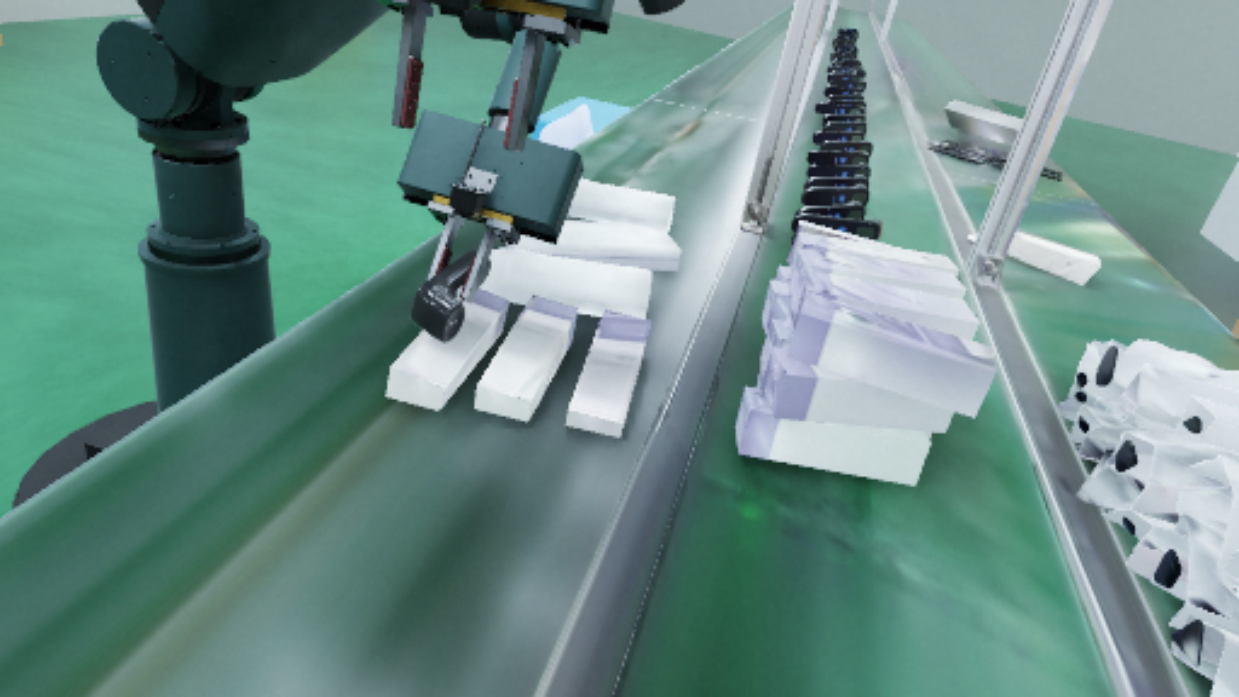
Q: Planning a pinch grasp on the product box at (x=606, y=361): how wide is it?
A: 0.051 m
Q: What distance is the product box at (x=606, y=361) from the camera at?
A: 0.732 m
